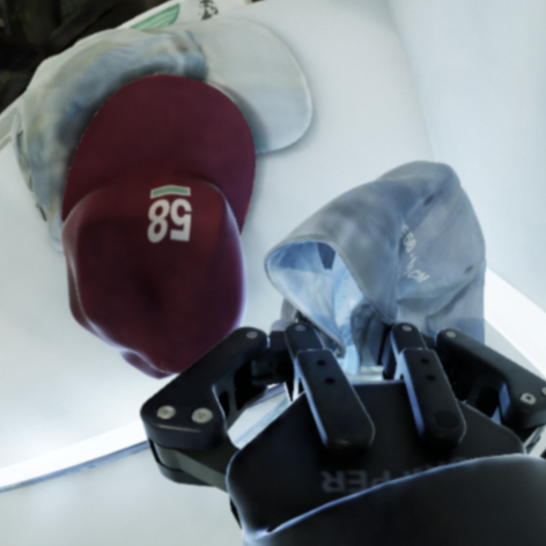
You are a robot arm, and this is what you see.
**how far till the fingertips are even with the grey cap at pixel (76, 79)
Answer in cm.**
Roughly 6.6 cm ahead of the tips.

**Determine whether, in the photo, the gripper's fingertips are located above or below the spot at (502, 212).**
In the photo, the gripper's fingertips are below the spot at (502, 212).

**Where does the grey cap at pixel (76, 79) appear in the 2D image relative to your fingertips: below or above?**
In the 2D image, the grey cap at pixel (76, 79) is above the fingertips.

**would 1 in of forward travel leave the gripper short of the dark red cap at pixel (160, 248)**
Yes.

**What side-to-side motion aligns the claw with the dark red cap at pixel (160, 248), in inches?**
4.7 in left, approximately.

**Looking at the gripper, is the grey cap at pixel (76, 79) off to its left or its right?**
For the grey cap at pixel (76, 79), it's left.

